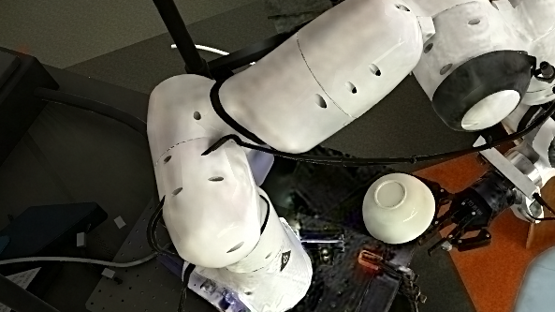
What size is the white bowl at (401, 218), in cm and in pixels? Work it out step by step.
Physical size: about 12.6 cm
Edge pixels: (362, 208), (434, 208)
Size in pixels = 434 - 362 = 72 px
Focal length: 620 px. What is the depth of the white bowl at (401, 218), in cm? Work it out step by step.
Distance = focal length * physical size / size in pixels = 620 * 12.6 / 72 = 108.5 cm
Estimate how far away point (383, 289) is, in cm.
105.4
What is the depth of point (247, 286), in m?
0.929
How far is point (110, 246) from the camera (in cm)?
115.8
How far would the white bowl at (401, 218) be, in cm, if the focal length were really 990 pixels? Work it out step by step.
Distance = focal length * physical size / size in pixels = 990 * 12.6 / 72 = 173.2 cm
